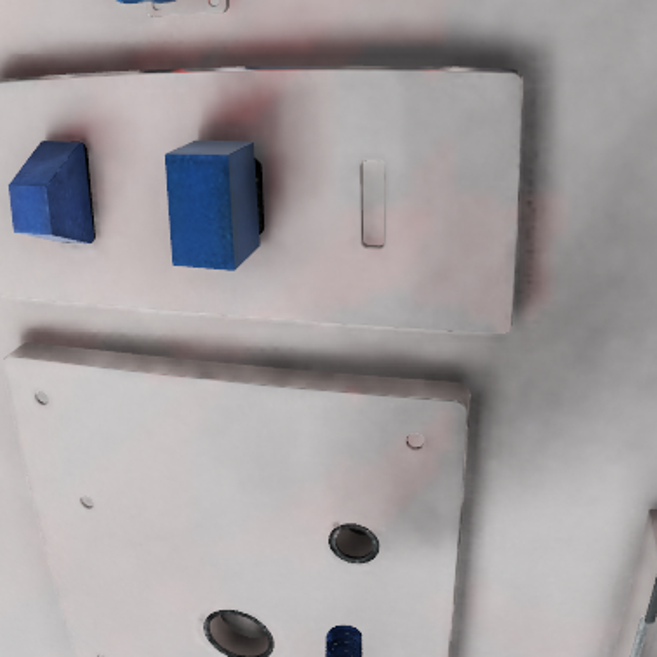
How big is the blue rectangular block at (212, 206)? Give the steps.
Real size: about 2.4 cm
Opposite edges: (208, 141), (216, 269)
Apparent size = sqrt((216 - 208)^2 + (269 - 141)^2) = 128 px
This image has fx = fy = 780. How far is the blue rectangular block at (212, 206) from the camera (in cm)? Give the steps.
Distance = focal length * real size / apparent size = 780 * 2.4 / 128 = 14.6 cm
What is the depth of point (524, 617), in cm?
18.0
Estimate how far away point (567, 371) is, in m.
0.157
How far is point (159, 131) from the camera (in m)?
0.151
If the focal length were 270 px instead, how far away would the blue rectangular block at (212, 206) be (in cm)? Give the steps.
Distance = focal length * real size / apparent size = 270 * 2.4 / 128 = 5.1 cm
